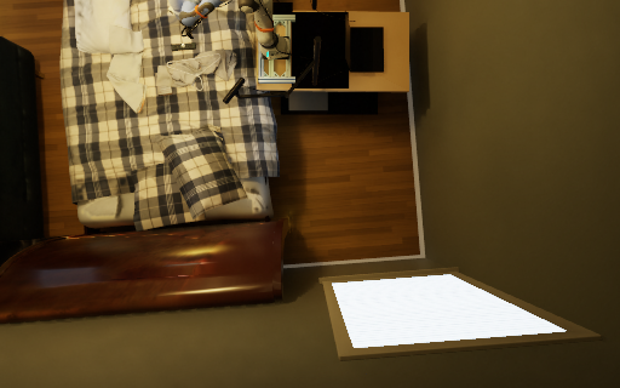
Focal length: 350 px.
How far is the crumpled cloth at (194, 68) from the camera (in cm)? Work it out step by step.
Real size: about 60.9 cm
Edges: (157, 74), (237, 62)
Size in the image = sqrt((237 - 157)^2 + (74 - 62)^2) = 81 px
Depth = focal length * real size / size in the image = 350 * 60.9 / 81 = 263.1 cm
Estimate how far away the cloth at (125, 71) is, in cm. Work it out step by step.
Real size: about 56.1 cm
Edges: (123, 28), (127, 104)
Size in the image = sqrt((127 - 123)^2 + (104 - 28)^2) = 76 px
Depth = focal length * real size / size in the image = 350 * 56.1 / 76 = 258.4 cm
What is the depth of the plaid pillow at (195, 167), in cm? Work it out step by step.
Real size: about 39.0 cm
Edges: (174, 177), (226, 155)
Size in the image = sqrt((226 - 174)^2 + (177 - 155)^2) = 56 px
Depth = focal length * real size / size in the image = 350 * 39.0 / 56 = 243.8 cm
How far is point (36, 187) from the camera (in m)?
3.006
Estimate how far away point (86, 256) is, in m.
2.248
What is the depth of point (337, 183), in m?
3.314
